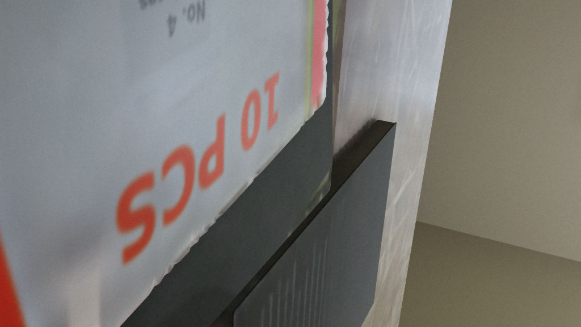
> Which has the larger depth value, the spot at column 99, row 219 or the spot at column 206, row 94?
The spot at column 206, row 94
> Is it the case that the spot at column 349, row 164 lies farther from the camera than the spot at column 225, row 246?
Yes
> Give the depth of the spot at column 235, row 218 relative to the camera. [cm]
19.9 centimeters
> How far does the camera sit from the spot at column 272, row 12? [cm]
16.6 centimeters
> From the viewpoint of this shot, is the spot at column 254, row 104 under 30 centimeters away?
Yes
